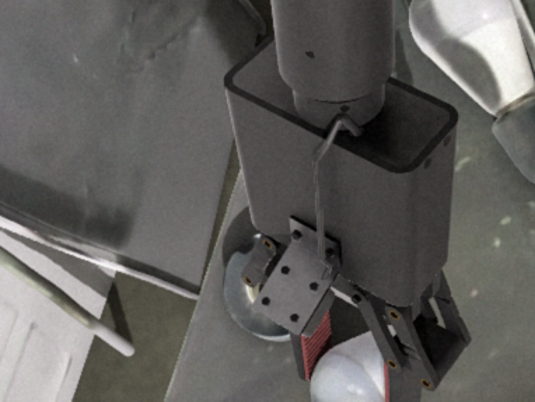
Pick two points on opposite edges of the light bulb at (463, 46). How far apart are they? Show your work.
Actual size ≈ 5.5 cm
Endpoints: (437, 64), (513, 15)
Size in the image = √((513 - 437)² + (64 - 15)²) = 90 px
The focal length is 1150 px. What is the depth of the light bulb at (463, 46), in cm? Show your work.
Distance = focal length × actual size / size in the image = 1150 × 5.5 / 90 = 70.3 cm
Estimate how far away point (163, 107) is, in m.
1.373
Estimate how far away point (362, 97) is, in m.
0.454
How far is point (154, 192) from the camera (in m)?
1.365
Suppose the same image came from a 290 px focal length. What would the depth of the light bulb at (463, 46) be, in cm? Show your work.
Distance = focal length × actual size / size in the image = 290 × 5.5 / 90 = 17.7 cm
